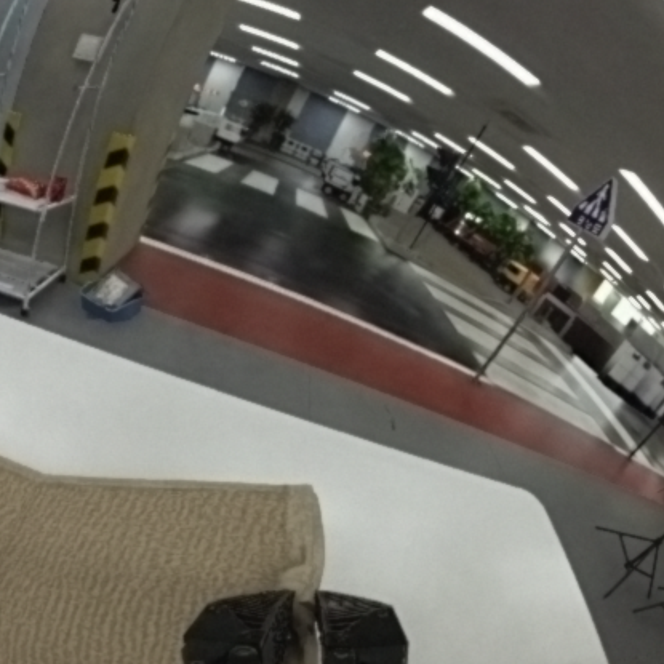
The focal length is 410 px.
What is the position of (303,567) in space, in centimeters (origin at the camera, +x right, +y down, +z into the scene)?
(-1.4, 11.3, 17.7)

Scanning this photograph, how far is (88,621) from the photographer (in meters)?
0.140

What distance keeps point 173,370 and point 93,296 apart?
1.906 feet

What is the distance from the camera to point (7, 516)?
18.8cm

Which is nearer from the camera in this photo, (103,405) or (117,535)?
(117,535)

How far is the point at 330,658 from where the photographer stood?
0.085 meters

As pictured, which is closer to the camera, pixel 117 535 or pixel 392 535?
pixel 117 535

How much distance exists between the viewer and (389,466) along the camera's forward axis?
45.6 centimetres

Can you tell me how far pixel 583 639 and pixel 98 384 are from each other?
0.621 metres

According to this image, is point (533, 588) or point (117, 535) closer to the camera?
point (117, 535)

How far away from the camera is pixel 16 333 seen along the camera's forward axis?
34.7 cm

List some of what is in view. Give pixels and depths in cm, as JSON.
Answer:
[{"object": "rack", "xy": [16, 285], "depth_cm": 148.7}]

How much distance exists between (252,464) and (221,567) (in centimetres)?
18.1

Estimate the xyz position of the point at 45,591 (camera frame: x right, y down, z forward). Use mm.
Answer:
(-155, 131, 150)

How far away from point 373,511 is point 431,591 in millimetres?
100

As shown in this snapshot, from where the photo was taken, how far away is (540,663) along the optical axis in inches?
11.16

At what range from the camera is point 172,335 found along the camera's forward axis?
6.133 feet

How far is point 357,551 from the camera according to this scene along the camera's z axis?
32.9cm
